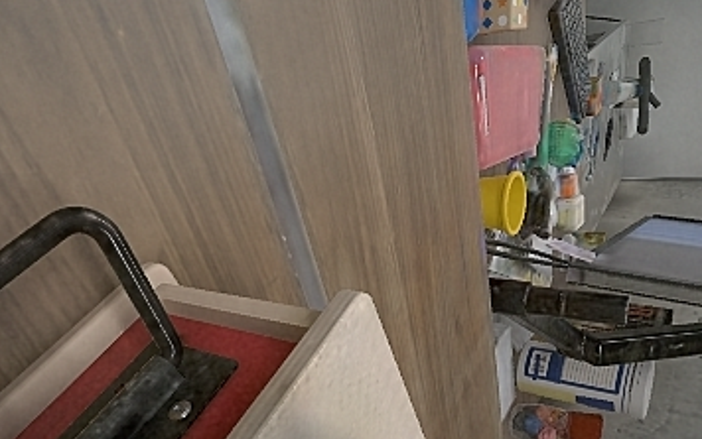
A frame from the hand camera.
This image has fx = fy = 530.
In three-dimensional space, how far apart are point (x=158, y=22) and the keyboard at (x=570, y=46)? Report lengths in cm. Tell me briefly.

Roughly 91.4 centimeters in a straight line.

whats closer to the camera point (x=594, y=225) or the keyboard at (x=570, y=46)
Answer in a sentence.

It's the keyboard at (x=570, y=46).

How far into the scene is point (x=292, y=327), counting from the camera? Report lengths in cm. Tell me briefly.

Estimated at 17.3 centimeters.

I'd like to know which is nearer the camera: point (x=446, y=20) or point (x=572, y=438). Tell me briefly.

Point (x=446, y=20), I think.

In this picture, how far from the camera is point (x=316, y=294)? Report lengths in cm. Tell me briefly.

32.3 centimeters.

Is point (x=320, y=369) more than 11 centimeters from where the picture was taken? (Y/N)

Y

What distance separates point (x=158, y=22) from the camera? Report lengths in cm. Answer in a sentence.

The depth is 23.5 centimeters.

